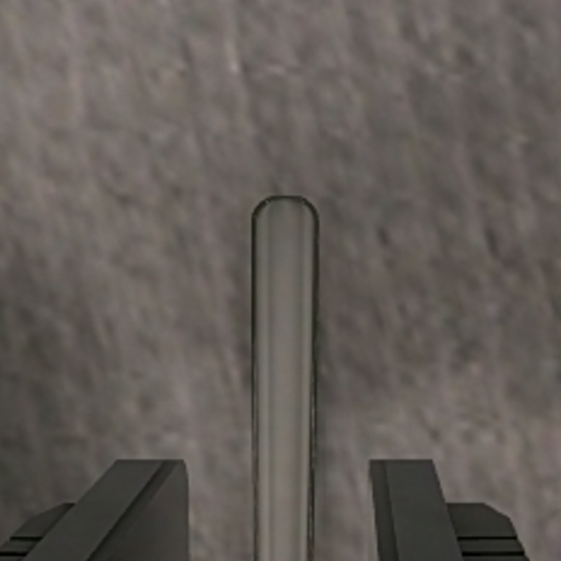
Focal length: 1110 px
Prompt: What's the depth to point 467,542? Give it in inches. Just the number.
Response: 4.0

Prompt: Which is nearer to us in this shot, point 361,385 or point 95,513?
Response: point 95,513

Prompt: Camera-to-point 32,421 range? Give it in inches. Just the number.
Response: 6.8

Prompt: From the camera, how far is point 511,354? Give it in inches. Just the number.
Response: 6.5

